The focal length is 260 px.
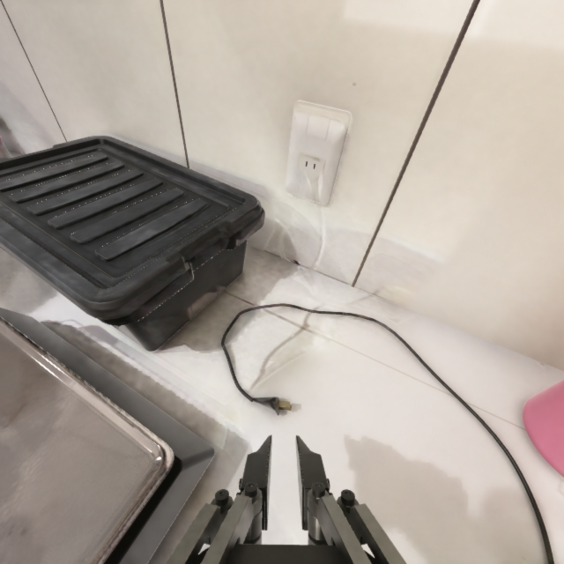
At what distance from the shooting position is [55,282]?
0.257 metres

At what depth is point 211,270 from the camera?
39.1 centimetres

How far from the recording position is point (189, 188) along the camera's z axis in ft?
1.392

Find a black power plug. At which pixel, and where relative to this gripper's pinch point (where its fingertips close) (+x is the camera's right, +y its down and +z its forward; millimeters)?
[273,405], offset (-11, 35, 121)

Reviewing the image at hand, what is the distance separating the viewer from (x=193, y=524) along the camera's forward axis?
9.6cm

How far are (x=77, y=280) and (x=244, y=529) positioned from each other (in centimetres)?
26.4

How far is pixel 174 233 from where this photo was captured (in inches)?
13.48

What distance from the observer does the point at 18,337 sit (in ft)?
0.875

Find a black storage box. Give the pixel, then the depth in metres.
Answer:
(214, 275), 0.407 metres

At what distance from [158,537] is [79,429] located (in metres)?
0.116

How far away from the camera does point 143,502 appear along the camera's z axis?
186mm

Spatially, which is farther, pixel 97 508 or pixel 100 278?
pixel 100 278

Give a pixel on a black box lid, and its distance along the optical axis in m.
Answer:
(142, 233), 0.328 m

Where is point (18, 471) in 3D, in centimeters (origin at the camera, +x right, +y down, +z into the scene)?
(-19.7, 14.1, 19.2)

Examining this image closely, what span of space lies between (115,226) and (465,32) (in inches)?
17.05

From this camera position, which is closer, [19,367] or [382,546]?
[382,546]

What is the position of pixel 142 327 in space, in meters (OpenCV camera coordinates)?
(-0.174, 0.056, 0.320)

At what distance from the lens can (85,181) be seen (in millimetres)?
410

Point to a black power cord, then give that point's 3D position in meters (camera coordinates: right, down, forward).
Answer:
(523, 479), at (0.283, 0.232, 0.302)

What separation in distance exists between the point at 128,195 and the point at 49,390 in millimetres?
277

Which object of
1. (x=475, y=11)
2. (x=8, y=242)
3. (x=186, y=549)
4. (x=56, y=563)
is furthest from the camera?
(x=8, y=242)
